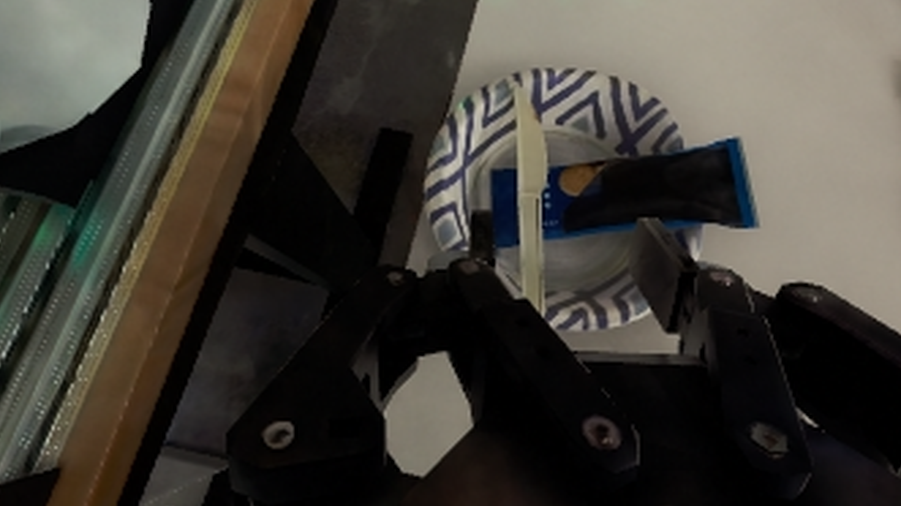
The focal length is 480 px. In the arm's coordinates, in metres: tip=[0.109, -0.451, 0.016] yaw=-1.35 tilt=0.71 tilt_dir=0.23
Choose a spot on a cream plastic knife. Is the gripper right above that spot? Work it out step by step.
Cream plastic knife: pixel (532, 186)
Where the gripper would land: (530, 269)
Gap right in the image ≈ 0.002 m
Gap up in the image ≈ 0.045 m
Image right, in the arm's axes = (cos(yaw), sin(yaw)) = (cos(-1.35), sin(-1.35)) = (0.219, -0.976)
Image up, in the arm's axes = (-sin(yaw), cos(yaw)) = (0.976, 0.219)
Move = gap right × image right + gap up × image up = 0.002 × (0.219, -0.976) + 0.045 × (0.976, 0.219) = (0.044, 0.008) m
Goal = tip + move = (0.109, -0.451) + (0.044, 0.008) = (0.153, -0.443) m
Length of the move = √(0.044² + 0.008²) = 0.045 m
Lined up (within 0.02 m)? 0.045 ≥ 0.02, so no
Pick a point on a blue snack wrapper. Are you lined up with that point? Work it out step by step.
Blue snack wrapper: pixel (632, 194)
Where the gripper would land: (530, 269)
Gap right in the image ≈ 0.055 m
Gap up in the image ≈ 0.042 m
Image right, in the arm's axes = (cos(yaw), sin(yaw)) = (cos(-1.35), sin(-1.35)) = (0.219, -0.976)
Image up, in the arm's axes = (-sin(yaw), cos(yaw)) = (0.976, 0.219)
Move = gap right × image right + gap up × image up = 0.055 × (0.219, -0.976) + 0.042 × (0.976, 0.219) = (0.053, -0.044) m
Goal = tip + move = (0.109, -0.451) + (0.053, -0.044) = (0.162, -0.495) m
Length of the move = √(0.053² + (-0.044)²) = 0.069 m
Lined up (within 0.02 m)? 0.069 ≥ 0.02, so no
